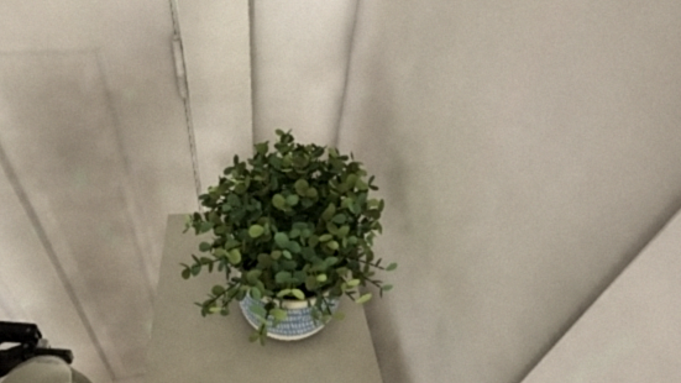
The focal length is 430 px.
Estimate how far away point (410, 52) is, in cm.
52.2
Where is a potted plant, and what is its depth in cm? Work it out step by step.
Location: (299, 272)
Edge pixels: (234, 154), (330, 318)
Size in the image = sqrt((330 - 234)^2 + (318 - 154)^2) = 190 px
Real size: about 21.7 cm
Distance = focal length * real size / size in the image = 430 * 21.7 / 190 = 49.1 cm
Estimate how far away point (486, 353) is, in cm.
39.2
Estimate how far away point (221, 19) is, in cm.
68.1
